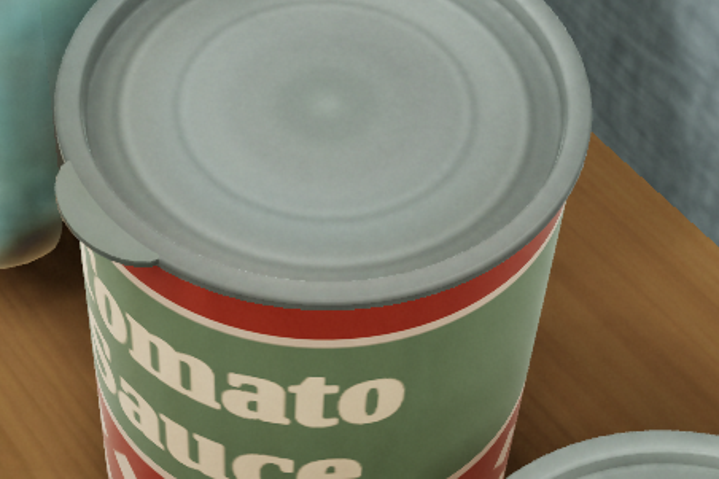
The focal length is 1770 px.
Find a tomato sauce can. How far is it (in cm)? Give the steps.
Pixel: (365, 212)
Opposite edges: (55, 196), (567, 196)
Apparent span = 567 - 55 = 512 px
Physical span ≈ 5.9 cm
Depth = focal length · physical span / apparent span = 1770 · 5.9 / 512 = 20.4 cm
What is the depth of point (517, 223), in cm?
20.3
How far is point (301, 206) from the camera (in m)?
0.21
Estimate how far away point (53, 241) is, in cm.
26.6
